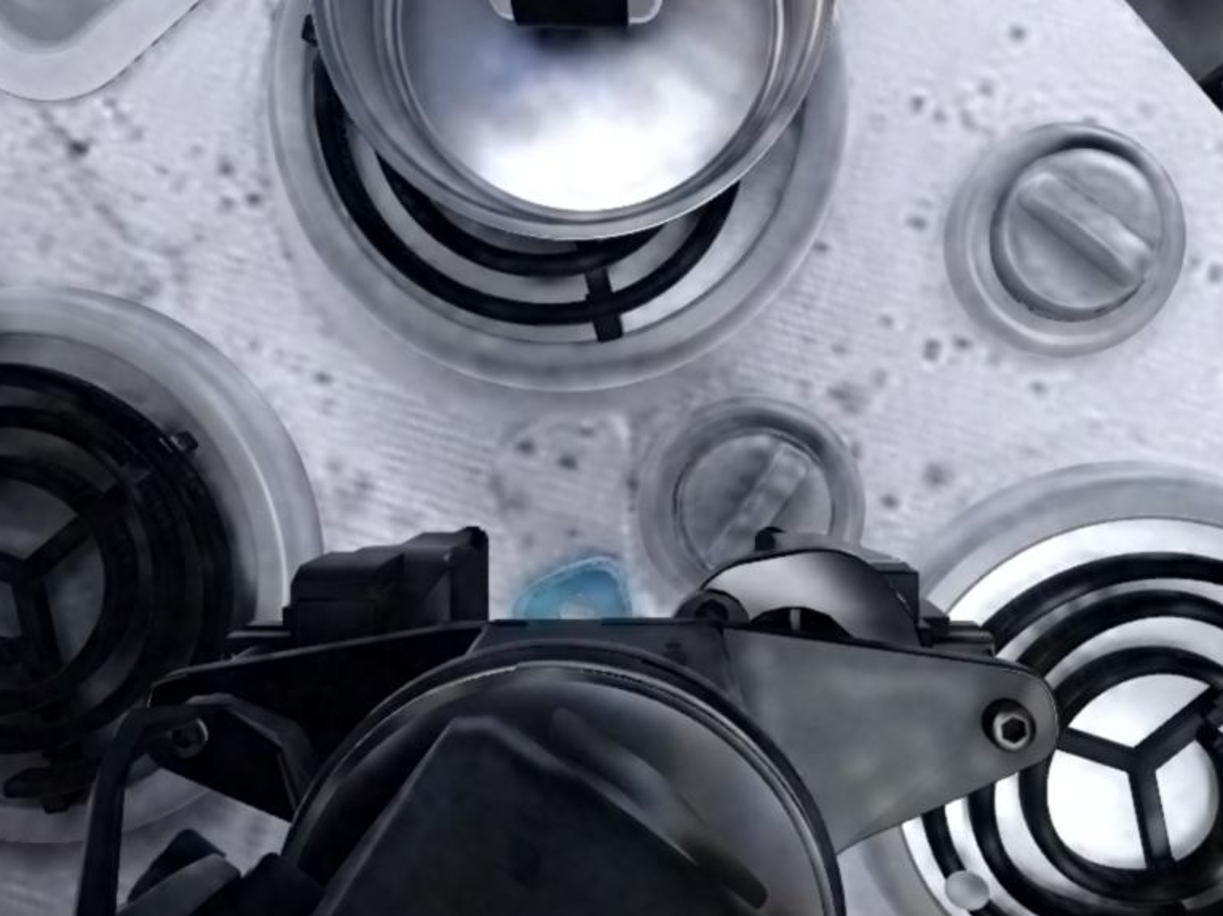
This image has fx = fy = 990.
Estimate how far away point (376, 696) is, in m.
0.111
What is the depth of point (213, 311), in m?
0.238
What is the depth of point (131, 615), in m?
0.230
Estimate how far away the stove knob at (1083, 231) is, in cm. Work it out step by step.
Real size ≈ 3.7 cm
Edges: (989, 231), (1163, 231)
Apparent size = 1163 - 989 = 174 px
Distance = focal length · real size / apparent size = 990 · 3.7 / 174 = 21.1 cm
